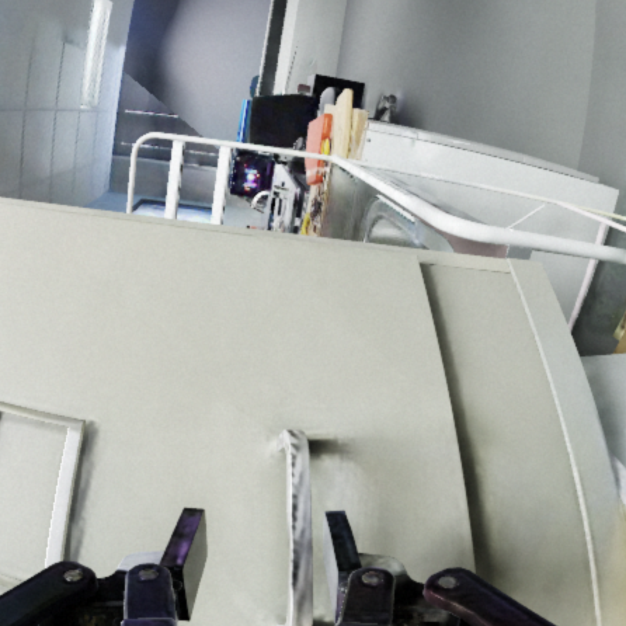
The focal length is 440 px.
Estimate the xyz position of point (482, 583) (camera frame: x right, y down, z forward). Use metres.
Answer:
(0.043, 0.070, 0.092)

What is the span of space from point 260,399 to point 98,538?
0.330 feet

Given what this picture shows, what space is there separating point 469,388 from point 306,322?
0.107 m

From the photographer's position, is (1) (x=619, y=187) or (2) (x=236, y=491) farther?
(1) (x=619, y=187)

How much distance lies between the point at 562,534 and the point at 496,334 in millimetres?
139

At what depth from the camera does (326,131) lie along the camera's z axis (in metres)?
1.120

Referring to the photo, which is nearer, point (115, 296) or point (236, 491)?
point (236, 491)

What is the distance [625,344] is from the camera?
0.936 meters

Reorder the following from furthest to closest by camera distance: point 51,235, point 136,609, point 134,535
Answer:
point 51,235
point 134,535
point 136,609

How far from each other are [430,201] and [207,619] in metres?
0.537

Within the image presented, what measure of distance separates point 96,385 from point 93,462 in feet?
0.126

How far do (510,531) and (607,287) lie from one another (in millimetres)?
1260

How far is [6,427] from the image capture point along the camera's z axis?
165mm

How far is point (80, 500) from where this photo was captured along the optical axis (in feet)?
0.528

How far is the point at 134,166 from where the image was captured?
0.797m

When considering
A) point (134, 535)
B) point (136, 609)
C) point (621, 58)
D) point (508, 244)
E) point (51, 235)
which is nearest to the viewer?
point (136, 609)

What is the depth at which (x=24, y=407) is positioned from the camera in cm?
17.3

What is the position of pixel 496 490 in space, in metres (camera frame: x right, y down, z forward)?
(0.101, 0.102, 0.219)

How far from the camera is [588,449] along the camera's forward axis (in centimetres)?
24.3

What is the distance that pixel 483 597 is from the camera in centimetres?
8.6

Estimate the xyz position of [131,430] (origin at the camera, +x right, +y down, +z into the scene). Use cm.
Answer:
(-8.1, 5.6, 18.5)

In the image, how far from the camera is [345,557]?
0.113 metres

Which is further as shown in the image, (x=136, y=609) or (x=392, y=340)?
(x=392, y=340)
